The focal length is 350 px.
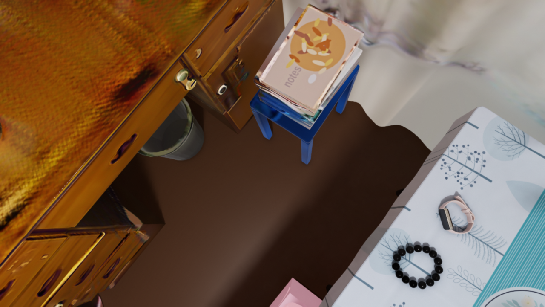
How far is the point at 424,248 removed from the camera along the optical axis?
2.241 feet

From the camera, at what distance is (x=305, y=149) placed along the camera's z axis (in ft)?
3.871

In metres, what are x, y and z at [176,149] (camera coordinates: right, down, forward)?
(-0.355, -0.015, 1.277)

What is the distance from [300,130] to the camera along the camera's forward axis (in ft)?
3.465

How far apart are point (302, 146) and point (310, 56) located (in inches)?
14.02

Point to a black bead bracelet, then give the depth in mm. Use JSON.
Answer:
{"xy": [394, 266], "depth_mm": 680}

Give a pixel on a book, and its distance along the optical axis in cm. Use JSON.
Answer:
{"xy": [308, 53], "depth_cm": 89.9}

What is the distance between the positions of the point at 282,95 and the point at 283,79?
42 millimetres

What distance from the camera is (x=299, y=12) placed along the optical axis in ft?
3.106

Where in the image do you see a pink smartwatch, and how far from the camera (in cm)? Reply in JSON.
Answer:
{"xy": [446, 216], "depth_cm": 67.8}

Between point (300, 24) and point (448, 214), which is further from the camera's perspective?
point (300, 24)

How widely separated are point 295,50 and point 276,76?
86mm

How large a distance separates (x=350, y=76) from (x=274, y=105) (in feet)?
0.840

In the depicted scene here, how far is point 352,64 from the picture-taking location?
3.186 feet

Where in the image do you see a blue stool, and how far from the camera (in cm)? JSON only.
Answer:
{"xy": [291, 125], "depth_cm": 106.1}

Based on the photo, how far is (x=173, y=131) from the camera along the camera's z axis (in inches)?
60.69

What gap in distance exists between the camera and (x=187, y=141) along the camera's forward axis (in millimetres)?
1307

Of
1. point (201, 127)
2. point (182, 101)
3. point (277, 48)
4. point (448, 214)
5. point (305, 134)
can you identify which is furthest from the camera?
point (201, 127)

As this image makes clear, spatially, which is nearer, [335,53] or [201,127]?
[335,53]

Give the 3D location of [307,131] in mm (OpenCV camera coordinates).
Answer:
(107, -68, 1054)

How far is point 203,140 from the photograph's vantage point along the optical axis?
1537 mm
